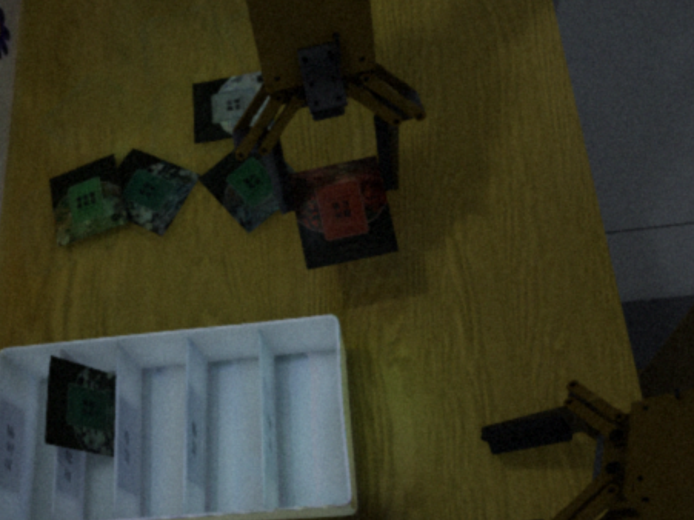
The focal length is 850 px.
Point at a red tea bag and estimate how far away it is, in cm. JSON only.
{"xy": [337, 228], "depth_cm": 72.7}
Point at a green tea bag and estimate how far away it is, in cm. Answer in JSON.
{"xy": [97, 197], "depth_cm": 89.3}
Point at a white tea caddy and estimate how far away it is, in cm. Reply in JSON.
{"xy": [210, 462], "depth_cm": 76.8}
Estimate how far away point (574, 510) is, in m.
0.56
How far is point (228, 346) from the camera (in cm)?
77.4
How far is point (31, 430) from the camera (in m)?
0.80
